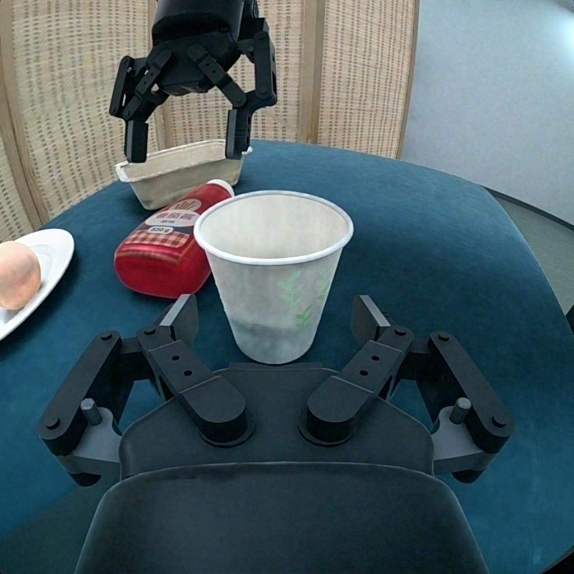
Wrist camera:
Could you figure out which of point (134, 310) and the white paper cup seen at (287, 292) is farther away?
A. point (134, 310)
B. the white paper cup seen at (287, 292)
A. point (134, 310)
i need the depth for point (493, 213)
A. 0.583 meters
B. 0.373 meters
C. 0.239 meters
B. 0.373 meters
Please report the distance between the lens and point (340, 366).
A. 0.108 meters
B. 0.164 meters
B. 0.164 meters
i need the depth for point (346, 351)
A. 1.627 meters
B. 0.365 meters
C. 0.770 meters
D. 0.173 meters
D. 0.173 meters
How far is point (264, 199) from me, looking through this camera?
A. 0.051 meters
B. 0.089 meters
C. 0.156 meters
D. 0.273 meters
C. 0.156 meters
